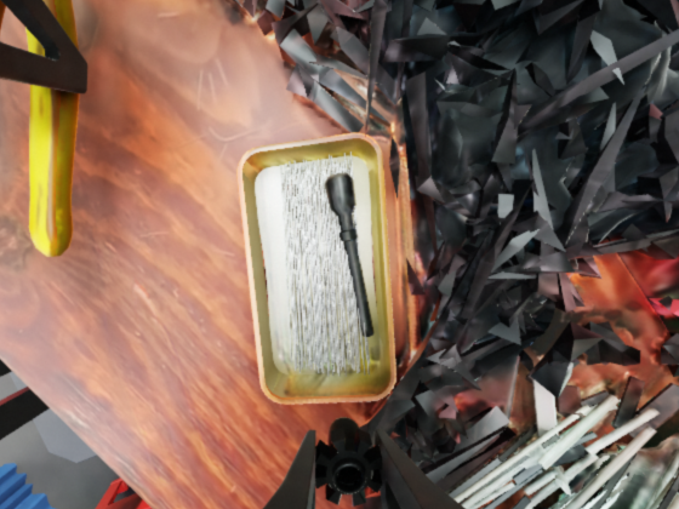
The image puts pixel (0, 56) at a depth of 6.1 centimeters.
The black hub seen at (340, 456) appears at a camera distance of 8.6 centimeters.
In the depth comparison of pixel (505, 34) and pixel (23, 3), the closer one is pixel (23, 3).
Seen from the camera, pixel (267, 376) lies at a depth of 13.2 centimeters.
